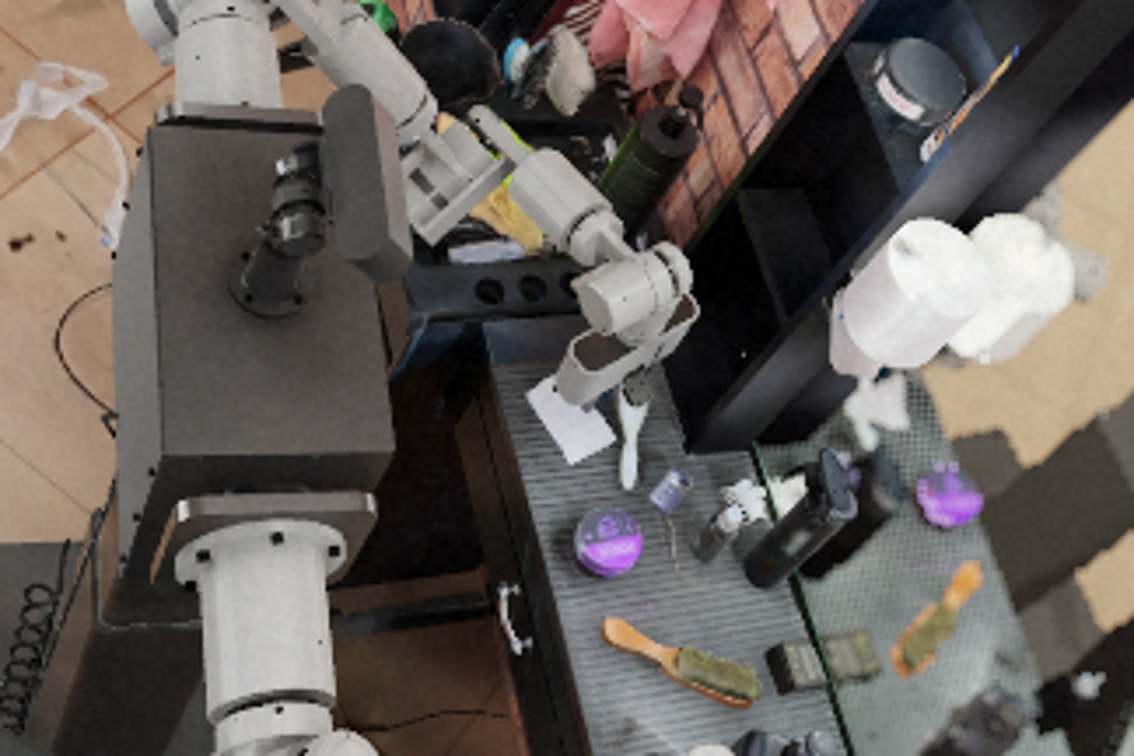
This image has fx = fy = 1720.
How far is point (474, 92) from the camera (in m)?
2.182
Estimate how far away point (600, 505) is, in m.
1.979
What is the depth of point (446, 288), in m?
2.083
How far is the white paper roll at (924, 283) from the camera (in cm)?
169.7
